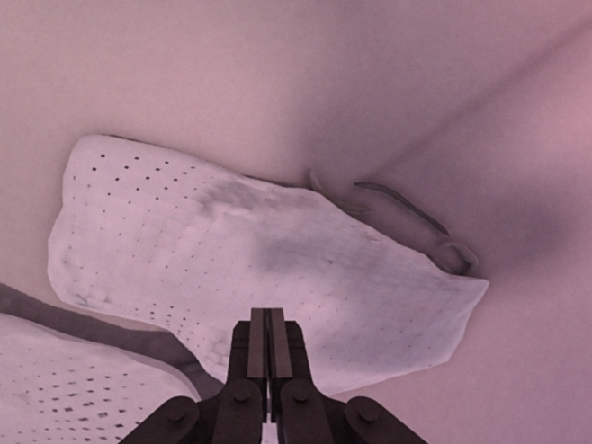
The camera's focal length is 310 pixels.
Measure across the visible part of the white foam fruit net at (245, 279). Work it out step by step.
Physical size ≈ 28.7 cm
Edges: (54, 223), (458, 343)
Size in pixels = √((458 - 54)² + (343 - 223)²) = 421 px
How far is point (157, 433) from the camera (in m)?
0.08
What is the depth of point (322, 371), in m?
0.23
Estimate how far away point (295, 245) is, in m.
0.19
